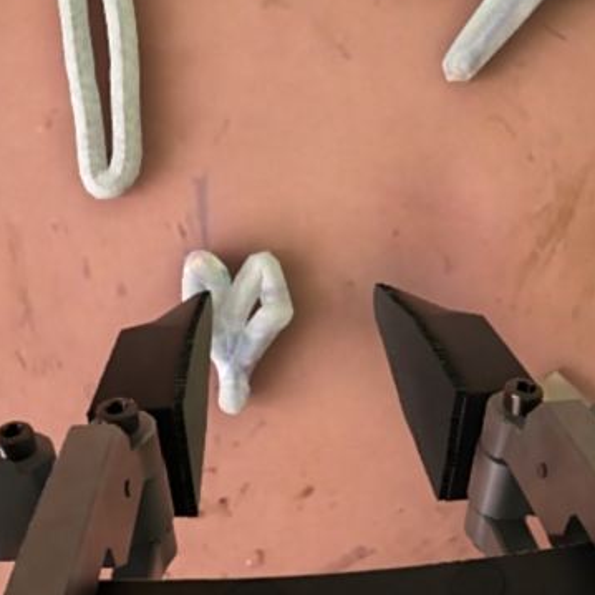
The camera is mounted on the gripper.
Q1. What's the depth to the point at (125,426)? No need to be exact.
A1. about 7 cm

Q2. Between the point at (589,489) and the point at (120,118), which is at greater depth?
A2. the point at (120,118)

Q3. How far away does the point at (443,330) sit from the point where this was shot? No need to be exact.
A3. about 10 cm

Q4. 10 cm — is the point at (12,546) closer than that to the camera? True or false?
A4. true

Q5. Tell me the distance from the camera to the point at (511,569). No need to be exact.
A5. about 5 cm

